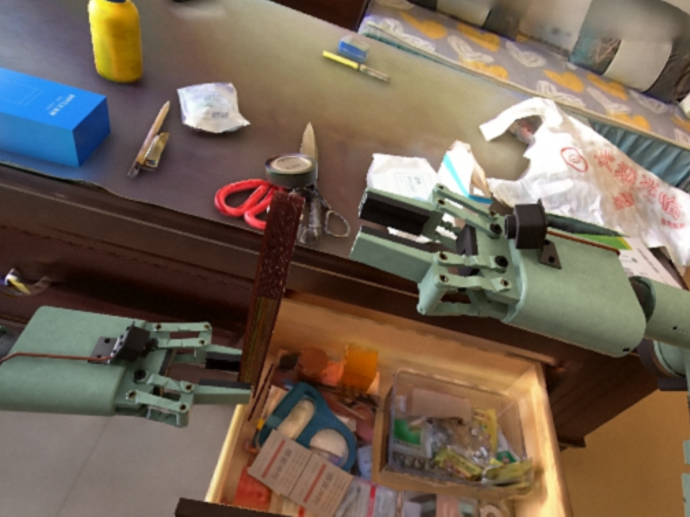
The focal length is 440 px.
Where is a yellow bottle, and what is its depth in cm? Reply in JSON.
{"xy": [119, 32], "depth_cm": 57.2}
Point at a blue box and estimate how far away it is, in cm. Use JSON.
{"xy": [65, 134], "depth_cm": 46.0}
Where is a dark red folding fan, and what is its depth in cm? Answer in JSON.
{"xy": [286, 234], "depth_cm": 31.3}
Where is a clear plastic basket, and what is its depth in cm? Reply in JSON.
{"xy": [494, 494], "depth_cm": 65.3}
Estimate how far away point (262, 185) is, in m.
0.55
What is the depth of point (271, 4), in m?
1.01
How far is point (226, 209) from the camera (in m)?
0.50
